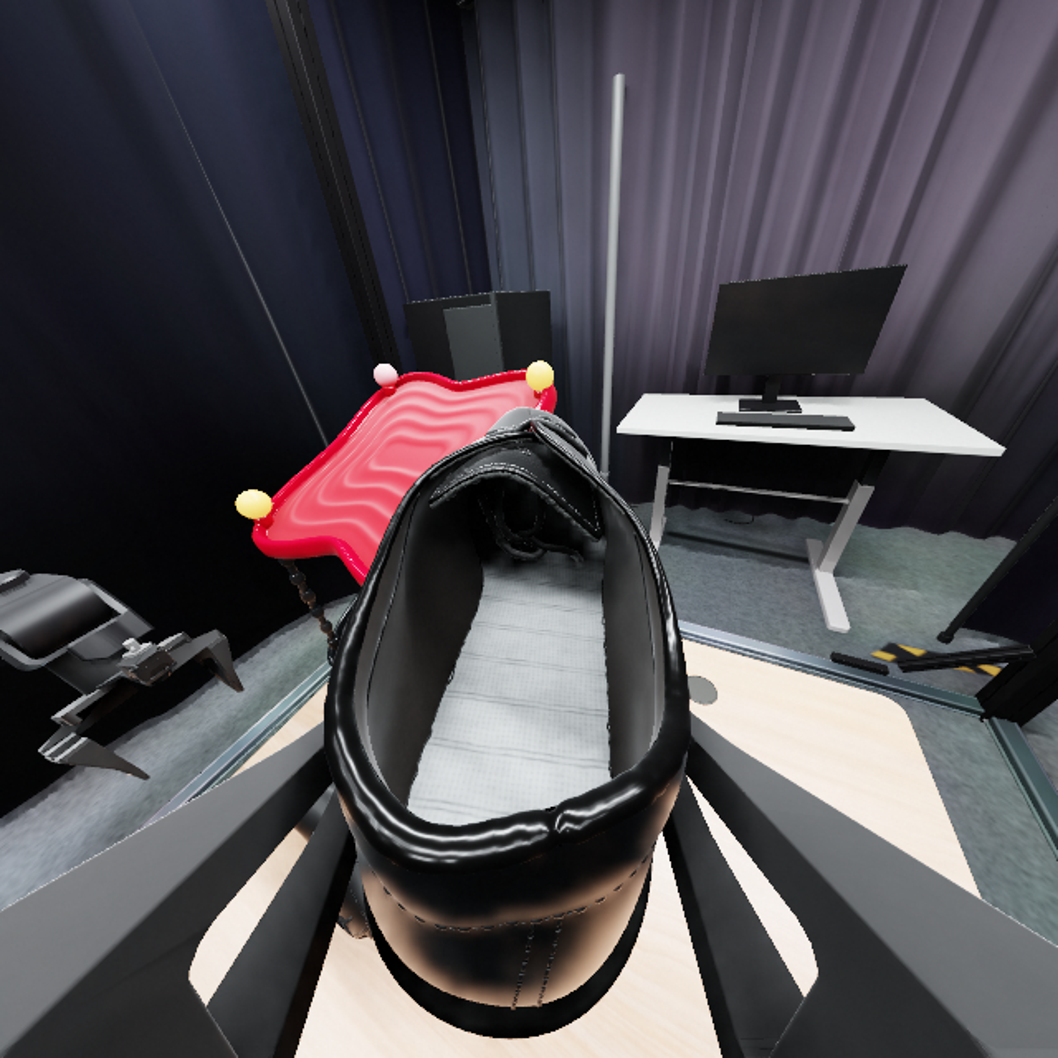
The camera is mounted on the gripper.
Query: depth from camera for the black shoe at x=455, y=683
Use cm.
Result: roughly 12.3cm
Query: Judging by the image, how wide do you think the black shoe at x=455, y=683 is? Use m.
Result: roughly 0.062m
